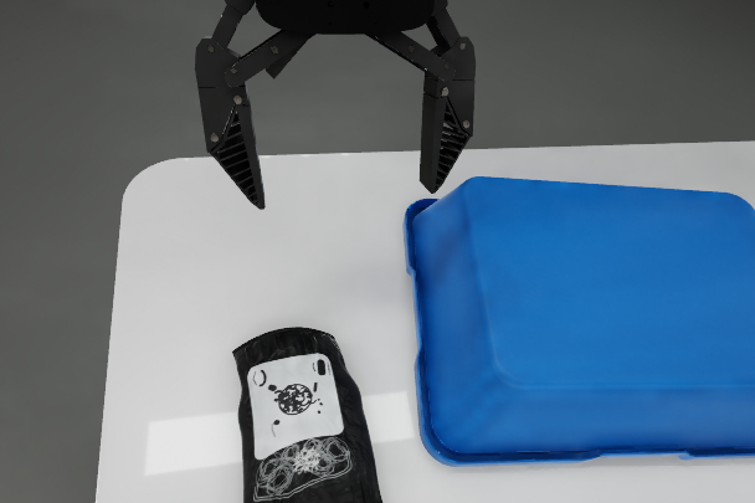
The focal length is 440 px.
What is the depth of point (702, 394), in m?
0.28
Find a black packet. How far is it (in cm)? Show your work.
Pixel: (325, 450)
Opposite edges: (242, 449), (367, 423)
Apparent size = √((367 - 242)² + (449 - 423)²) = 128 px
Actual size ≈ 8.2 cm
Distance from the camera = focal length · actual size / apparent size = 440 · 8.2 / 128 = 28.2 cm
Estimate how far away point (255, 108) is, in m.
1.52
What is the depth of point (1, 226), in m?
1.17
